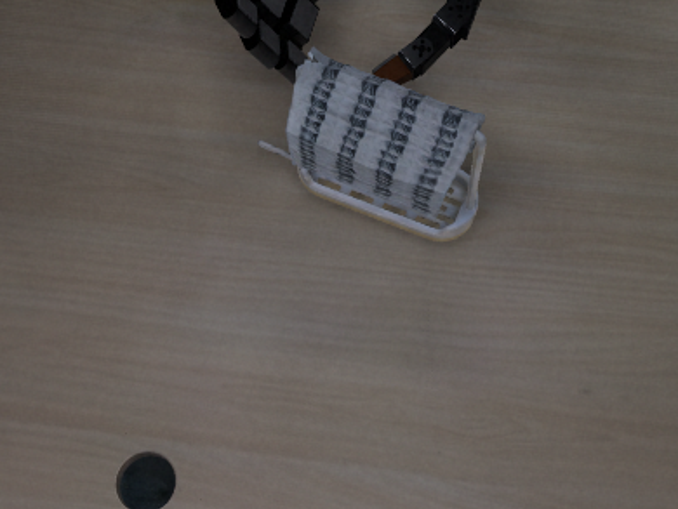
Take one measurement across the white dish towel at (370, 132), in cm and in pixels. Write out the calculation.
Actual size ≈ 14.0 cm
Edge pixels: (292, 101), (460, 168)
Size in the image = √((460 - 292)² + (168 - 101)²) = 181 px
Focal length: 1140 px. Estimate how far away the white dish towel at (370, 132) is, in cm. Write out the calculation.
Depth = focal length × actual size / size in the image = 1140 × 14.0 / 181 = 88.2 cm
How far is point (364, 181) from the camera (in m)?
0.94
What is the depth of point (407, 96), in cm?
85.4
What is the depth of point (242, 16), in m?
0.94
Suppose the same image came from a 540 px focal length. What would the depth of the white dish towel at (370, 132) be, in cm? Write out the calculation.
Depth = focal length × actual size / size in the image = 540 × 14.0 / 181 = 41.8 cm
